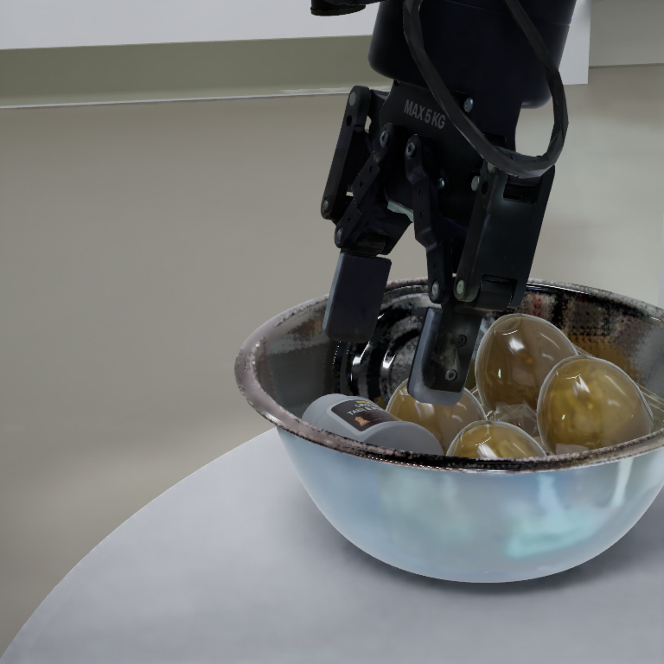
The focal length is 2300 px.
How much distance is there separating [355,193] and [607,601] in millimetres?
193

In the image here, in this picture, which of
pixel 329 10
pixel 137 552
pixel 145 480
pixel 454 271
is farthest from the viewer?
pixel 145 480

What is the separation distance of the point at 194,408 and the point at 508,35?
2014 millimetres

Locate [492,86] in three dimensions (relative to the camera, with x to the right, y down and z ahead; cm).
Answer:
(6.1, -9.3, 87.1)

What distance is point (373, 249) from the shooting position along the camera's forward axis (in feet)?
3.147

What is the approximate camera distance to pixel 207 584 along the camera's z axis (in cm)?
92.2

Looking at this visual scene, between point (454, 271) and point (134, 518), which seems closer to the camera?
point (454, 271)

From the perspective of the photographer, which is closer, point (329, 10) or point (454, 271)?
point (329, 10)

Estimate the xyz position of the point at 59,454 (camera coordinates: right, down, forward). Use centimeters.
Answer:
(-32.4, 14.5, 273.2)

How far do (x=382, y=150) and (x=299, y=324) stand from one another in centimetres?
10.1

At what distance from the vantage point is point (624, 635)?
0.884 meters

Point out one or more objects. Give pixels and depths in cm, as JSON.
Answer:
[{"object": "metal bowl", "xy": [381, 498], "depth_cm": 87.8}]

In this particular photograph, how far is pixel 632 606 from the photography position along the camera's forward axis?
0.905m

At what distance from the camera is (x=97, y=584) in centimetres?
92.3

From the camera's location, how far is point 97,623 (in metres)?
0.894

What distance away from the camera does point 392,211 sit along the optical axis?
0.942 m

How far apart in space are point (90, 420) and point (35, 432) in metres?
0.072

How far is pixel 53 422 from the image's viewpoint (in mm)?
2815
